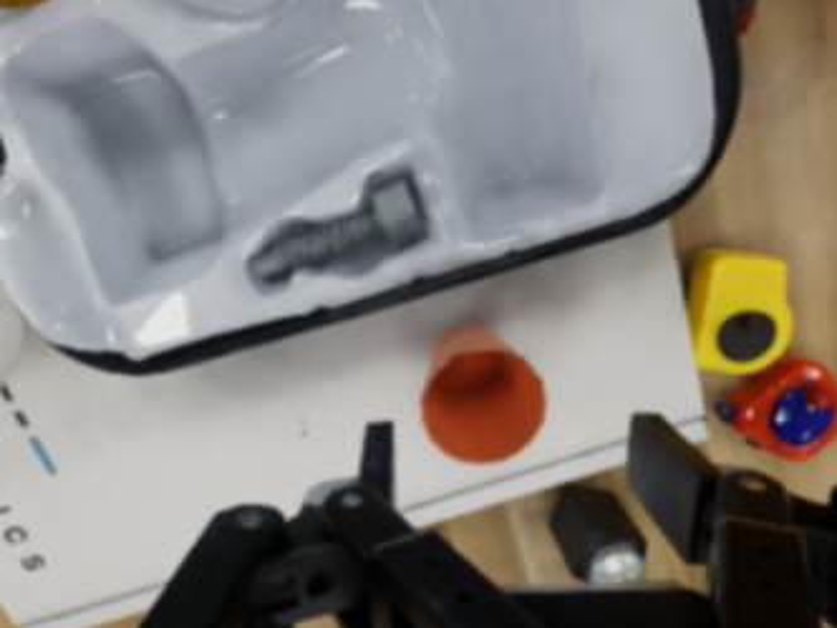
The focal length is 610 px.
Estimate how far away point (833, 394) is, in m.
0.346
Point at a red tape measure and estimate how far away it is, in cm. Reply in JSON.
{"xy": [790, 397], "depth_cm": 34.5}
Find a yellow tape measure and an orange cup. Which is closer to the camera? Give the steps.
Yellow tape measure: at (760, 319), depth ≈ 31.3 cm
Orange cup: at (472, 419), depth ≈ 22.9 cm
Compare the depths: 22.9 < 31.3
Closer to the camera: orange cup
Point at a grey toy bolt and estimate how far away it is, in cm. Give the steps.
Pixel: (399, 215)
Endpoints: (255, 270), (415, 202)
Span in the image = √((415 − 255)² + (270 − 202)²) = 174 px
Real span ≈ 5.2 cm
Distance from the camera = focal length × real span / span in the image = 610 × 5.2 / 174 = 18.2 cm
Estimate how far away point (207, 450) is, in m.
0.256
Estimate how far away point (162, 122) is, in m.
0.198
